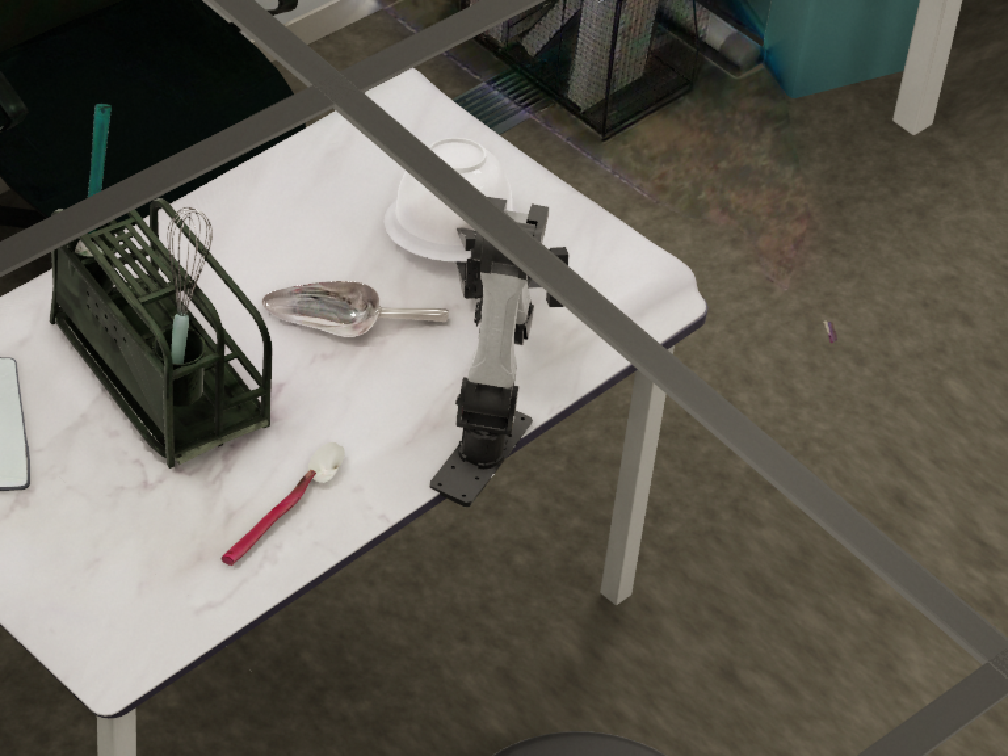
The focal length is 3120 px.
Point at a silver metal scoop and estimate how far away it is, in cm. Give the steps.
Position in the image: (349, 303)
Endpoints: (265, 309), (445, 309)
Span in pixels = 445 - 265 = 180 px
Physical span: about 27.5 cm
Depth = focal length * physical span / span in pixels = 3120 * 27.5 / 180 = 476.7 cm
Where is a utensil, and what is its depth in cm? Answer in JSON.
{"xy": [334, 456], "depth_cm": 454.2}
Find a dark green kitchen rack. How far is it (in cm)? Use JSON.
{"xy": [137, 309], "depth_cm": 436.7}
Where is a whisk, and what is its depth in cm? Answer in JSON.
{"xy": [176, 356], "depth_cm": 441.9}
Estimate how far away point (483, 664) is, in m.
5.21
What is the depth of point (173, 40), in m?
5.54
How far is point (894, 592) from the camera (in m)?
5.39
